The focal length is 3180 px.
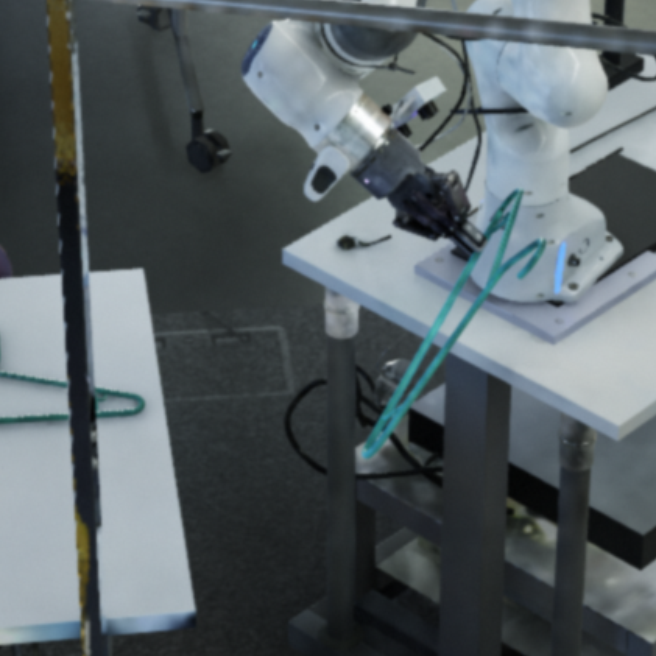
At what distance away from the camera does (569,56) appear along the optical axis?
13.156 feet

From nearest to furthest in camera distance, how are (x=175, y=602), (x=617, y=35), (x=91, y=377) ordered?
(x=617, y=35) < (x=91, y=377) < (x=175, y=602)

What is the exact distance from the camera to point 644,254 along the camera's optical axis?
4350 millimetres

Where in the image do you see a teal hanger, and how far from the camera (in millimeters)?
(390, 412), 3532 millimeters

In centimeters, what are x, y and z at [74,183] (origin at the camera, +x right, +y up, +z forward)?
(-26.9, 15.4, 337.7)

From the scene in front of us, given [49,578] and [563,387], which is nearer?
[49,578]

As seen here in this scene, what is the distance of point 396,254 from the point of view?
4376 mm

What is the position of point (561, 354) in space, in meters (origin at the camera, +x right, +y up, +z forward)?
(0.308, -0.035, 4.182)

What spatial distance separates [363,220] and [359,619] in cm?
69.8

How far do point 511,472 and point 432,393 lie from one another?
0.671 feet

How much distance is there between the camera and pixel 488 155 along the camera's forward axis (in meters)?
4.184

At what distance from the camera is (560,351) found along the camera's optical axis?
4188 mm

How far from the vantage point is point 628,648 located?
173.23 inches

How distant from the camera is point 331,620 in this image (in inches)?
185.60

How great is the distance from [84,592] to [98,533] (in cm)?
8.3

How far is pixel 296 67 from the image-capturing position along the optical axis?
3.601m

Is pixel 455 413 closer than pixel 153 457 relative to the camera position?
No

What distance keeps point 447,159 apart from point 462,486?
49.1 cm
